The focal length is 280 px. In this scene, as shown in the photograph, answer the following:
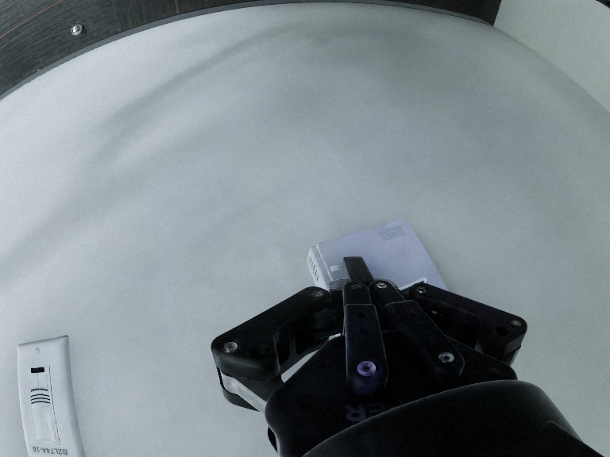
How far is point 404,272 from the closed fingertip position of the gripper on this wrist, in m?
0.042

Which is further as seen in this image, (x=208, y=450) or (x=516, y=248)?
(x=516, y=248)

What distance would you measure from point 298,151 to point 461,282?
20.3cm

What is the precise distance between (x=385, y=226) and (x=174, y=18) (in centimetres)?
96.5

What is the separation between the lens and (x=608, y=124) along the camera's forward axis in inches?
19.31

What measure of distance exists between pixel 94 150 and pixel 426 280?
0.411m

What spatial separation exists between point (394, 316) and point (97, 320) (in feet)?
0.732

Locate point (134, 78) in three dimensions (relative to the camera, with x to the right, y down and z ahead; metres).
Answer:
(-0.321, -0.282, 0.414)

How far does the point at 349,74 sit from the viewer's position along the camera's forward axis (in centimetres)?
40.0

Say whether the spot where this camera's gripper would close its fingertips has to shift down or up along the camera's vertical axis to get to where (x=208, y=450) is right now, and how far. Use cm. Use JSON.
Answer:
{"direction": "down", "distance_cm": 11.8}

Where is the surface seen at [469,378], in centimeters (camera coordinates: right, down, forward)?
(5.1, 4.7, 6.9)

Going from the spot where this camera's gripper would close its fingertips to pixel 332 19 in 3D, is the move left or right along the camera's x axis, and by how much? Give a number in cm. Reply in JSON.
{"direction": "right", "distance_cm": 4.4}

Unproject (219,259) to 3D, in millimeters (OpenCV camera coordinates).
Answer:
(-68, 25, 216)

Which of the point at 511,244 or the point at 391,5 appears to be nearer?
the point at 511,244

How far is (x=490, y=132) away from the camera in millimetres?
337

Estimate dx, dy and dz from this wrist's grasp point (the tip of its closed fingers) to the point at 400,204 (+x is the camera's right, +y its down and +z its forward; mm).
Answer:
(60, -49, 79)

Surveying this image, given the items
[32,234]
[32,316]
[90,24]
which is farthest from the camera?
[90,24]

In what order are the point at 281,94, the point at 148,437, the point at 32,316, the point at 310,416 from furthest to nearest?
the point at 281,94
the point at 32,316
the point at 148,437
the point at 310,416

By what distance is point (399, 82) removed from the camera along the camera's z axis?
0.398 metres

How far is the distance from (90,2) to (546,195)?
1267 mm

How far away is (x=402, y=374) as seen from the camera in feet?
0.247

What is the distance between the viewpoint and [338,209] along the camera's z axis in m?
0.247

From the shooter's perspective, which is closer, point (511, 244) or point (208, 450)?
point (208, 450)

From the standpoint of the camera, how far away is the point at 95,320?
179 millimetres

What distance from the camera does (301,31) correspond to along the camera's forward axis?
533 mm

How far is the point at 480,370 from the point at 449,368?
17 millimetres

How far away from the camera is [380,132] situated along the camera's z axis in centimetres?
31.4
